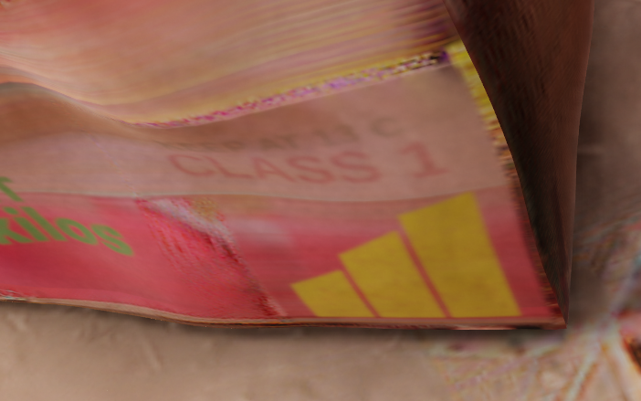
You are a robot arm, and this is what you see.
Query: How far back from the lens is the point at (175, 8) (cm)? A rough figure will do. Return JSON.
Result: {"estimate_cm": 27}
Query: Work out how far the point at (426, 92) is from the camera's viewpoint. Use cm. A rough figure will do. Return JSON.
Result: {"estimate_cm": 29}
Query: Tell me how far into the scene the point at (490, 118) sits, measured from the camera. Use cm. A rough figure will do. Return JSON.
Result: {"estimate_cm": 29}
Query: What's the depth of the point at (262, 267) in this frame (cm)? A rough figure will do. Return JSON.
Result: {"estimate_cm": 41}
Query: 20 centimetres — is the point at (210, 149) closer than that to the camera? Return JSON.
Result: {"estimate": false}
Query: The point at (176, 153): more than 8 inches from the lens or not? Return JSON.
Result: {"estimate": true}
